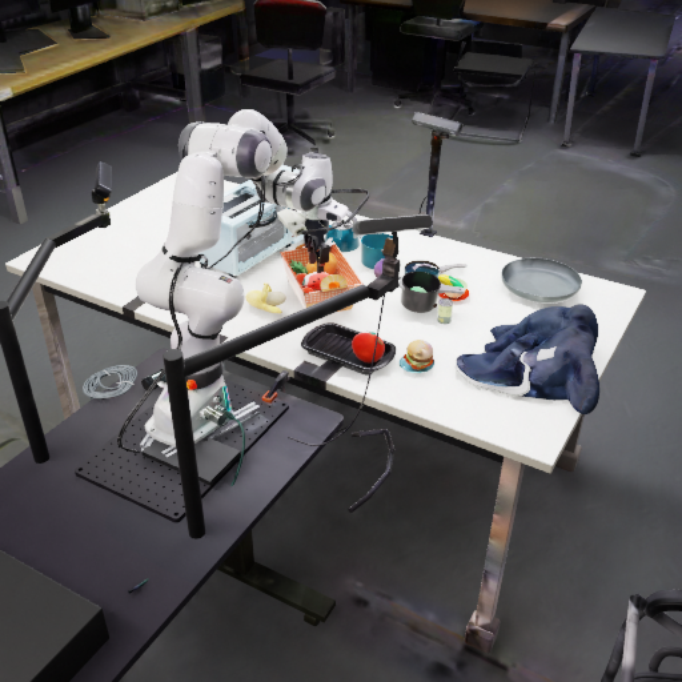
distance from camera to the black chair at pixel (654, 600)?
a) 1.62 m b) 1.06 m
a

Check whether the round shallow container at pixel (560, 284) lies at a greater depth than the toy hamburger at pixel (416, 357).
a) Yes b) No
a

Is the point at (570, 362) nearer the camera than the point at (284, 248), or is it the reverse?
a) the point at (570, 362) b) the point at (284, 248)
a

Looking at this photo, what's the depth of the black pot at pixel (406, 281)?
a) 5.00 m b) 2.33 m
b

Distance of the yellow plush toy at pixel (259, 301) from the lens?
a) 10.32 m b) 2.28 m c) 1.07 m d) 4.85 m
b

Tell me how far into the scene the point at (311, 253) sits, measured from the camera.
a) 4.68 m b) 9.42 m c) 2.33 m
c

